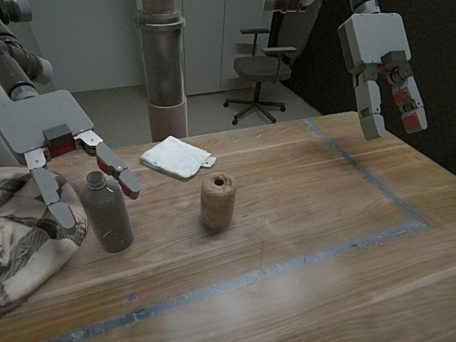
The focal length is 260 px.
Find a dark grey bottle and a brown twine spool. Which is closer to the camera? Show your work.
Dark grey bottle: at (114, 220), depth ≈ 43.7 cm
Brown twine spool: at (220, 205), depth ≈ 48.9 cm
Compare the depths: 43.7 < 48.9
Closer to the camera: dark grey bottle
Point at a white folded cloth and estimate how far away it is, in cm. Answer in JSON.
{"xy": [183, 166], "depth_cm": 66.9}
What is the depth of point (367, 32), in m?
0.567
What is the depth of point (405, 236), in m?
0.538
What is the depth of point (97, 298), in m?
0.436
